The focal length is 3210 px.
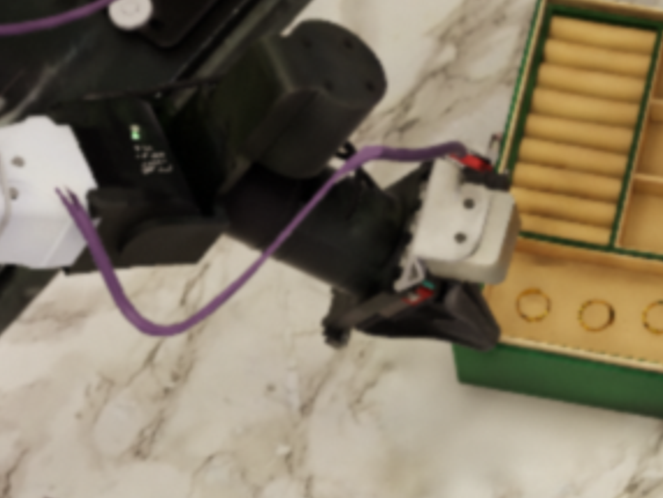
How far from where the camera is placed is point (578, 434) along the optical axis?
70.53 inches

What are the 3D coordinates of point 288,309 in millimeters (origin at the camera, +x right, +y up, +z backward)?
(-25, -35, -1846)

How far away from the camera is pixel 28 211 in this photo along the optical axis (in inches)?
60.60

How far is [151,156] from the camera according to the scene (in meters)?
1.59

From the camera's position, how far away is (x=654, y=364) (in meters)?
1.73

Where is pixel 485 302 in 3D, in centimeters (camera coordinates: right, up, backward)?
(8.3, -2.9, -172.7)

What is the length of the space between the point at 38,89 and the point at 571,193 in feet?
1.11

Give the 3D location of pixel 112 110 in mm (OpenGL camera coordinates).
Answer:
(-108, 69, -1594)

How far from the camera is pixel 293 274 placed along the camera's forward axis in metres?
1.86

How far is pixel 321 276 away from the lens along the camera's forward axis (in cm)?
166.4

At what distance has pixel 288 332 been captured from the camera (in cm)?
183.9

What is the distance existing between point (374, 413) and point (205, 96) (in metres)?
0.28

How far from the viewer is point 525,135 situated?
1.82 m

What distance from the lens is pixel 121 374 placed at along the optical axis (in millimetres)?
1839

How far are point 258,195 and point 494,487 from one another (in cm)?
25.5

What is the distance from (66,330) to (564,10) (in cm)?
34.1
